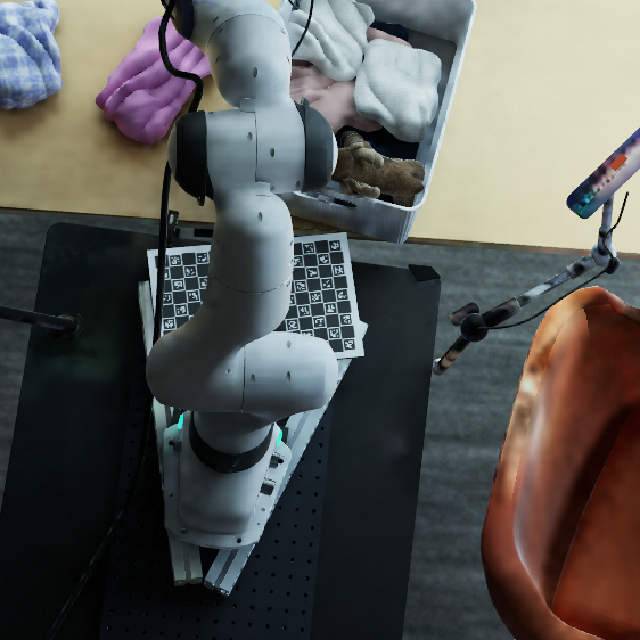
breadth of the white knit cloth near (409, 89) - 13 cm
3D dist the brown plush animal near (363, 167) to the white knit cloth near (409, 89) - 18 cm
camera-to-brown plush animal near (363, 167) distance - 431 cm
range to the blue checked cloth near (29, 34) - 443 cm
